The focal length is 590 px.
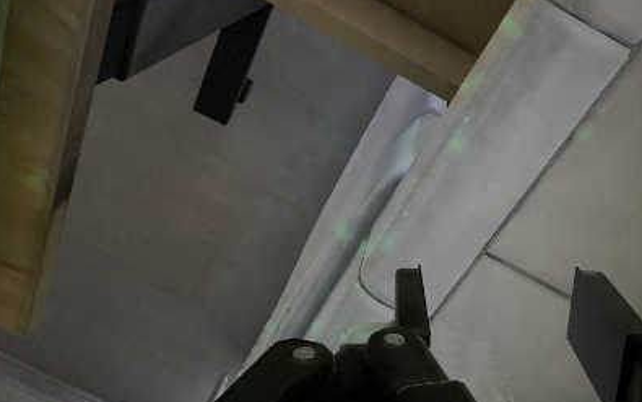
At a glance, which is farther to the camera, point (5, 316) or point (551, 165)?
point (5, 316)

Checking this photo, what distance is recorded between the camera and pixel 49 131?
1.587 ft

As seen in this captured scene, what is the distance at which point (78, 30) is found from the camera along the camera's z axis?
0.44 m

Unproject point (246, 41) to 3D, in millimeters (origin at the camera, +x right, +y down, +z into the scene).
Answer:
(-138, -297, 1121)

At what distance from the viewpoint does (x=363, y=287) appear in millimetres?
299

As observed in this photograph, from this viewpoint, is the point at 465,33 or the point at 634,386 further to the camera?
the point at 465,33

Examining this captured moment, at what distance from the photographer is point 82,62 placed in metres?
0.45

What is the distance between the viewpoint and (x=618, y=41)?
0.22 m

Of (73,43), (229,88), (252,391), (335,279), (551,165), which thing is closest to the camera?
(252,391)

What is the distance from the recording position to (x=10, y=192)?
520 millimetres

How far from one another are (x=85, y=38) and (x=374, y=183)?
24.1cm

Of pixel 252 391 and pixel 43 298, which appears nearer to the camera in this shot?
pixel 252 391

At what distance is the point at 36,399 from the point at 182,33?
4.684ft

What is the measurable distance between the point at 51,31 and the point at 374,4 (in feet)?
0.78

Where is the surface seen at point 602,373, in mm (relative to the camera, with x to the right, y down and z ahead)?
(66, 40, 132)

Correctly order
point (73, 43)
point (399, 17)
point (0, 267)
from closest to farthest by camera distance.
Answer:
point (399, 17), point (73, 43), point (0, 267)

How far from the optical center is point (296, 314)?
40.4 cm

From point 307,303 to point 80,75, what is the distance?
24.5cm

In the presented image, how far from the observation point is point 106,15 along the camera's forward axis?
1.479 ft

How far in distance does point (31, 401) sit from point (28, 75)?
151.9cm

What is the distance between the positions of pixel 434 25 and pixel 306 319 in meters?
0.22

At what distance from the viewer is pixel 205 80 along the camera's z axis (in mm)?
1172

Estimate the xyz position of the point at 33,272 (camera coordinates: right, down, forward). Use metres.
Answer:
(-0.263, 0.066, 0.557)
